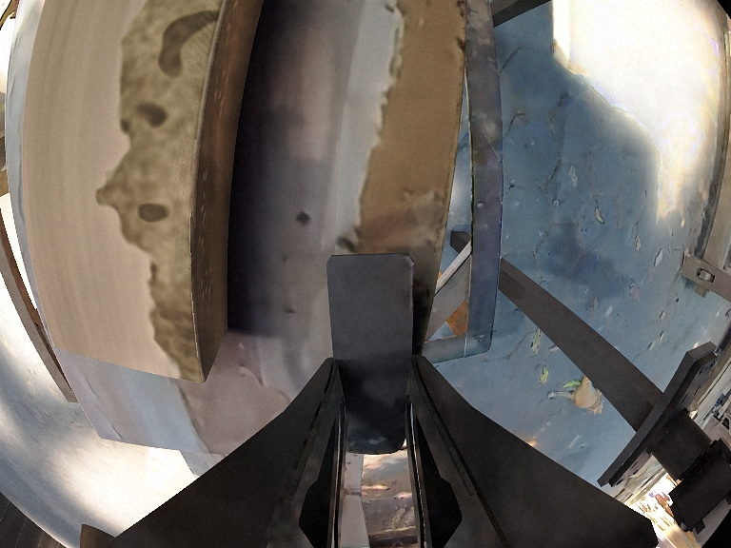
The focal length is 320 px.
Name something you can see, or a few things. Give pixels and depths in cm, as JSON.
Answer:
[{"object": "wooden block", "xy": [158, 117], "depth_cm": 5.1}]

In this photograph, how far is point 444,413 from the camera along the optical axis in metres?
0.060

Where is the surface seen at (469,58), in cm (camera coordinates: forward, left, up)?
(19.9, -8.0, 16.6)

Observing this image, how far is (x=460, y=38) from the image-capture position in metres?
0.078

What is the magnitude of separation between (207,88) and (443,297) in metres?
0.260

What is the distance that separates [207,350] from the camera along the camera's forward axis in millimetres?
82

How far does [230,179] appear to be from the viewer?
0.280ft

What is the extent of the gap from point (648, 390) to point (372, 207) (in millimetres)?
409

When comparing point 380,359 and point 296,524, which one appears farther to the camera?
point 380,359

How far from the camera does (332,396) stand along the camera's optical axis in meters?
0.073

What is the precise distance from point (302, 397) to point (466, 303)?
324mm

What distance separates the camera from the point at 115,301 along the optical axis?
0.214 feet

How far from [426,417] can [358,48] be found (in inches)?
3.86

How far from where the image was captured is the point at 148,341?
71 mm

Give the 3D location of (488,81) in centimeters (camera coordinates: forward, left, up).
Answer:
(20.8, -9.7, 15.2)

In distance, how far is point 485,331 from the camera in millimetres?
306

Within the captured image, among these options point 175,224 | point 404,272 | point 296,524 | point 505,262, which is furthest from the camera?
point 505,262
